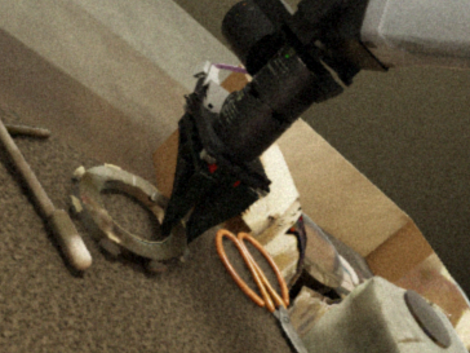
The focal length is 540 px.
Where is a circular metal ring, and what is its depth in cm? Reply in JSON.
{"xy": [164, 256], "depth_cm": 48.1}
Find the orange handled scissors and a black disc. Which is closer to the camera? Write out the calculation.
Orange handled scissors: pixel (283, 316), depth ≈ 59.0 cm
Black disc: pixel (421, 305), depth ≈ 72.7 cm
Depths: 59.0 < 72.7
Answer: orange handled scissors
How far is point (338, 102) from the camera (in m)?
2.460
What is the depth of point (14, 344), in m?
0.328
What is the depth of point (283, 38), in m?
0.504
